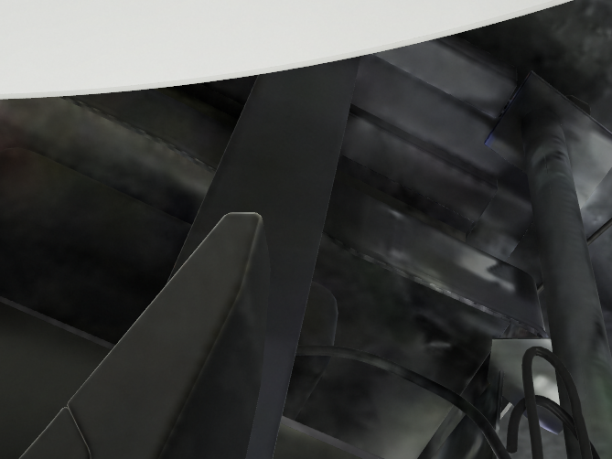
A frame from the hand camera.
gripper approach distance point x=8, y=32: 6.4 inches
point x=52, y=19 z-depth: 12.0 inches
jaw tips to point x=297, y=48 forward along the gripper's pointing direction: 6.3 inches
